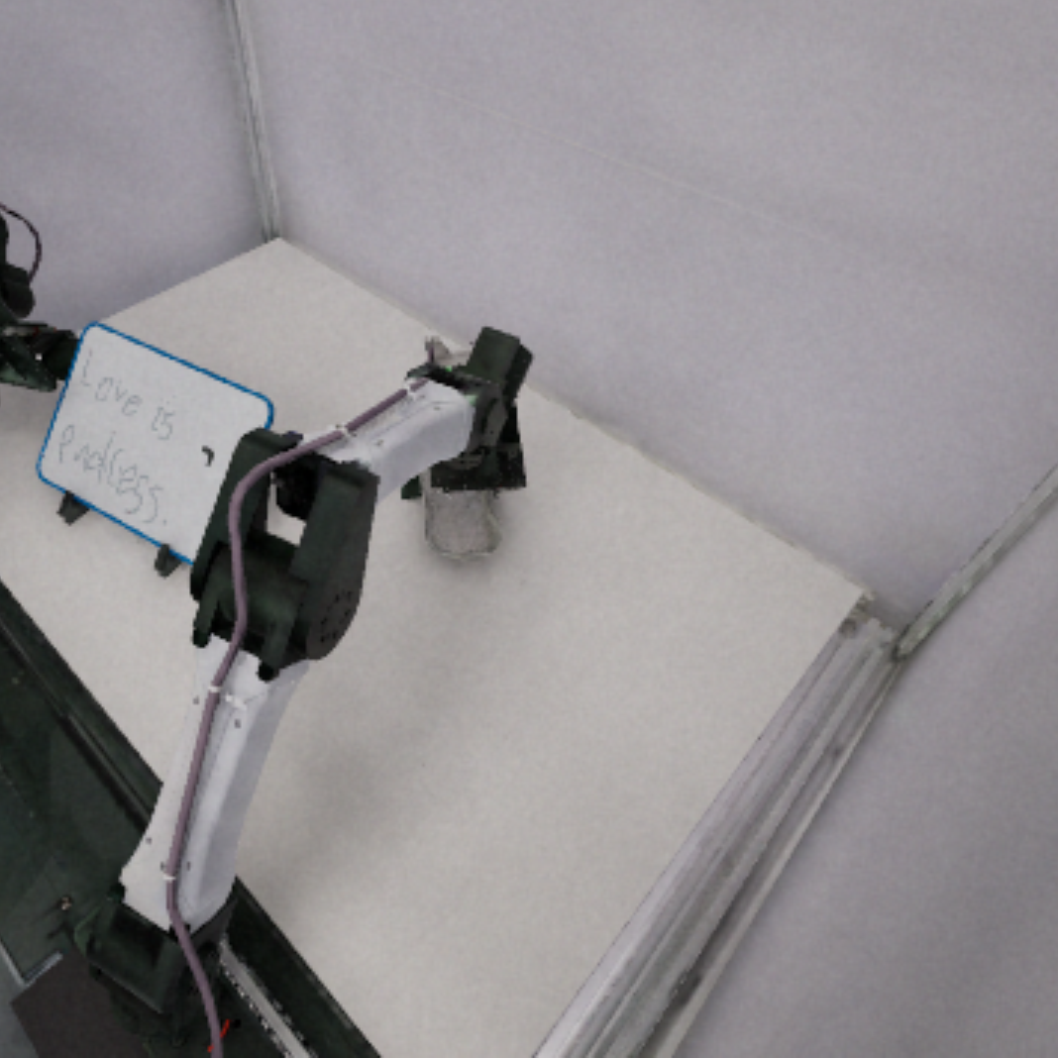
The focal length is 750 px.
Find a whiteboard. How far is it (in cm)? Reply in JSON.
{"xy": [153, 479], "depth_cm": 87.6}
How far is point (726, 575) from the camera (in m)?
0.892
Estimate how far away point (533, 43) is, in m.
0.837
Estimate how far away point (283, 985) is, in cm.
62.1
